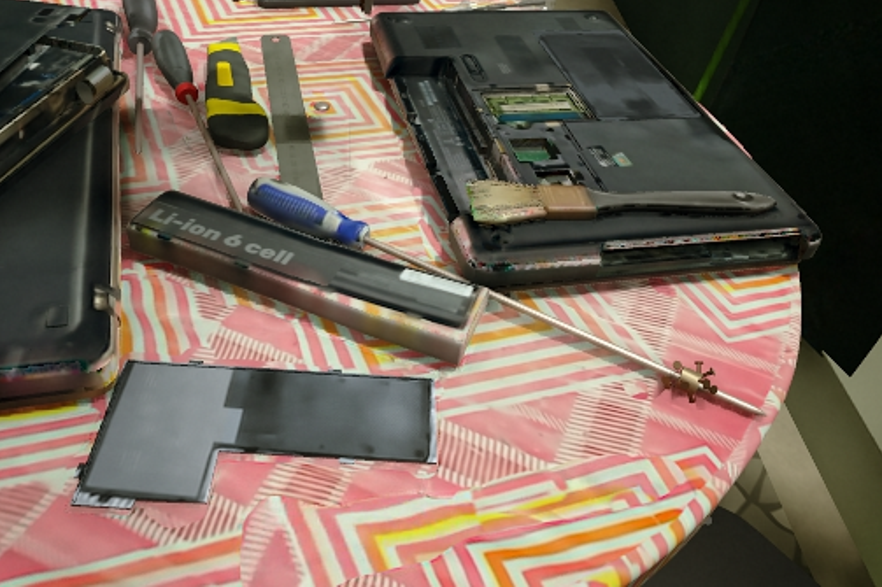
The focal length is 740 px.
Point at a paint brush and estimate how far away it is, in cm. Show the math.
Pixel: (498, 204)
Opposite edges: (470, 201), (750, 214)
Size in the image = sqrt((750 - 470)**2 + (214 - 201)**2) = 280 px
Real size ~ 17.4 cm
Distance from the camera = focal length * real size / size in the image = 740 * 17.4 / 280 = 46.0 cm
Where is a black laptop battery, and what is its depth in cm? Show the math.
Pixel: (386, 304)
Opposite edges: (135, 214), (475, 327)
Size in the image = sqrt((475 - 135)**2 + (327 - 214)**2) = 358 px
Real size ~ 20.5 cm
Distance from the camera = focal length * real size / size in the image = 740 * 20.5 / 358 = 42.4 cm
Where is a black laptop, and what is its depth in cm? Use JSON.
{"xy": [20, 279], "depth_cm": 36.9}
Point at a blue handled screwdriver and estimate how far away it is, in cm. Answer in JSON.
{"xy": [300, 216], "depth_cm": 44.2}
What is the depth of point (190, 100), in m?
0.544
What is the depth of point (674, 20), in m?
1.928
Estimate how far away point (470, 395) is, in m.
0.376
